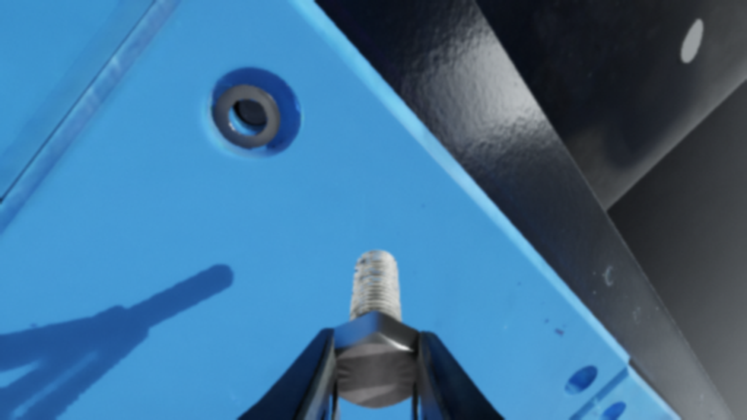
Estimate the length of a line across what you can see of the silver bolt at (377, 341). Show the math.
Real size ~ 5.1 cm
Edges: (377, 249), (377, 407)
Apparent size = 407 - 249 = 158 px
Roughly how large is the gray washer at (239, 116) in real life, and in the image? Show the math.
Real size ~ 2.9 cm
Edges: (214, 116), (279, 116)
Apparent size = 279 - 214 = 65 px
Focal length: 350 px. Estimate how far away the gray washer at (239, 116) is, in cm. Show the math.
Distance from the camera = focal length * real size / apparent size = 350 * 2.9 / 65 = 15.6 cm
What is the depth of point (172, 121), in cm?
14.9
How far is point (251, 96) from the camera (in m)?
0.17
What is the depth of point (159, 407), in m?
0.21
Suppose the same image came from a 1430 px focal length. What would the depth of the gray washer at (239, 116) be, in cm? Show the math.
Distance from the camera = focal length * real size / apparent size = 1430 * 2.9 / 65 = 63.8 cm
